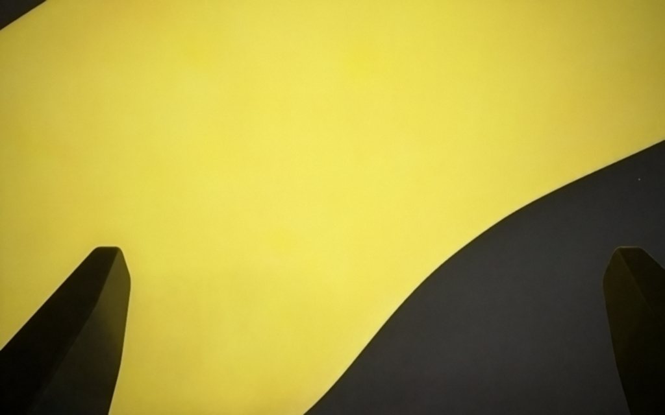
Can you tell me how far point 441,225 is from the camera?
0.166m

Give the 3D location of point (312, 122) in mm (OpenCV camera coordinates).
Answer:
(-5, -19, 155)

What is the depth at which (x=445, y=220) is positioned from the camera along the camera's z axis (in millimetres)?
165

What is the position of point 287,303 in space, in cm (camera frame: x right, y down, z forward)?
(-1.1, 2.4, 17.5)

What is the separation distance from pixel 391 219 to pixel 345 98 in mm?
31

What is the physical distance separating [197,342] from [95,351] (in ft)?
0.231

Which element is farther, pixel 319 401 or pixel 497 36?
pixel 319 401

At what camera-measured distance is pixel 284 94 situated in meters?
0.152

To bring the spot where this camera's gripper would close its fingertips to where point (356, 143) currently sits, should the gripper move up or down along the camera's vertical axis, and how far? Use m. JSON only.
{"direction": "up", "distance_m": 0.025}

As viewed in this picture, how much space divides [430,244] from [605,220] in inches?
3.88

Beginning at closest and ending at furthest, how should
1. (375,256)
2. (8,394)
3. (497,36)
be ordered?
1. (8,394)
2. (497,36)
3. (375,256)

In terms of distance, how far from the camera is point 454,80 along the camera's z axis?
0.495ft

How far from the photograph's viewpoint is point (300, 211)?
164 millimetres

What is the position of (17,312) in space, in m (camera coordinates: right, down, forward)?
(-0.078, 0.026, 0.174)

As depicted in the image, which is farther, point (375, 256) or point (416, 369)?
point (416, 369)

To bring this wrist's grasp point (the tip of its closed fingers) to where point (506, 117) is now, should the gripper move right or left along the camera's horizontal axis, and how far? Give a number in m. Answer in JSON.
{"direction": "right", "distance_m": 0.032}

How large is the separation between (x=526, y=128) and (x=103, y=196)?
9.8 centimetres

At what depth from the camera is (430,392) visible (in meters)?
0.268

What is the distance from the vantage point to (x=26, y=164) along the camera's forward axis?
158 mm

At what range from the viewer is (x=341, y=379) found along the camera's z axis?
0.265 metres

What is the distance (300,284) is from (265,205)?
0.90 inches

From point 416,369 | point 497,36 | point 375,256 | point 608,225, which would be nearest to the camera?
point 497,36

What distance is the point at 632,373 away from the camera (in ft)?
0.380

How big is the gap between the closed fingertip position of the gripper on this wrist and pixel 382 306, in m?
0.052

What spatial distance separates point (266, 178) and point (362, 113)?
2.7cm

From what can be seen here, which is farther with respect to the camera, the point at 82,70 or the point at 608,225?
the point at 608,225

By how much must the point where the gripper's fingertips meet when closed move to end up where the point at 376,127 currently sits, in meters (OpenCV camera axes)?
(0.004, -0.028, 0.030)
